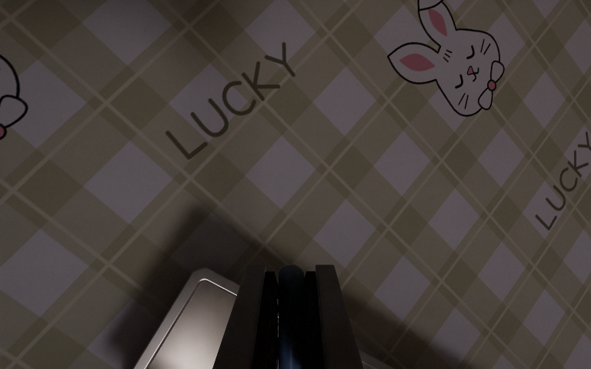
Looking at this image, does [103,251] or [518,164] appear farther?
[518,164]

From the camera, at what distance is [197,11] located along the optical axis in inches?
8.75

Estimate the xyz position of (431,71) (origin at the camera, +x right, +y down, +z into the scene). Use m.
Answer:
(0.099, -0.082, 0.273)

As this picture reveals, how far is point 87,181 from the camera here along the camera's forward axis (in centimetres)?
20.6

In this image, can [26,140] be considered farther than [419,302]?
No

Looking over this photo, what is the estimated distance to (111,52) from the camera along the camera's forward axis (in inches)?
8.21

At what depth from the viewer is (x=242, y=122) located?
23.1cm

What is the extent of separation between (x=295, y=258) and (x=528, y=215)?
20.0 cm

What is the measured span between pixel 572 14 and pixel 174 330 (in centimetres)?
39.2

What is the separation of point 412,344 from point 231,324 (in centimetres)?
24.9

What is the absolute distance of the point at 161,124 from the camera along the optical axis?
217 millimetres

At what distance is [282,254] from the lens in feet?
0.789

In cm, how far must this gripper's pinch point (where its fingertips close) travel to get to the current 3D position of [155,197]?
15.8

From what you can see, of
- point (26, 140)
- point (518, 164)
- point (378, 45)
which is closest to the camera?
point (26, 140)

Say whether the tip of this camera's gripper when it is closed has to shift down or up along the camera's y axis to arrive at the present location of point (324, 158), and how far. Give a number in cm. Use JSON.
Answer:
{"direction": "up", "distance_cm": 4.6}

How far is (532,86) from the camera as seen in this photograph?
302 millimetres

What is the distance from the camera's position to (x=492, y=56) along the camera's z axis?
11.41 inches

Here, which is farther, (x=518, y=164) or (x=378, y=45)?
(x=518, y=164)

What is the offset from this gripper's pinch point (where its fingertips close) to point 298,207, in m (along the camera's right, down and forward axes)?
(0.003, -0.014, 0.161)

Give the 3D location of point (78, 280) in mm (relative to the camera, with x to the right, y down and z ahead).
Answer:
(-119, 53, 205)

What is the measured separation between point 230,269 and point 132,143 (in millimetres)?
94

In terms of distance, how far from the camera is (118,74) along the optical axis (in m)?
0.210

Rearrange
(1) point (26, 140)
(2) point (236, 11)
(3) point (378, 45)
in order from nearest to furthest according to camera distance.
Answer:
(1) point (26, 140) → (2) point (236, 11) → (3) point (378, 45)

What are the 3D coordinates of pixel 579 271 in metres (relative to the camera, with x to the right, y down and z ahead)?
(0.244, 0.075, 0.322)

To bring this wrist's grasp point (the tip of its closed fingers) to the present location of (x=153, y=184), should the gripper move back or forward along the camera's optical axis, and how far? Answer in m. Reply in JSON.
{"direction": "forward", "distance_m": 0.134}

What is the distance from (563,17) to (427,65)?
14.4cm

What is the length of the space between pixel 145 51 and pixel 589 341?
1.376 feet
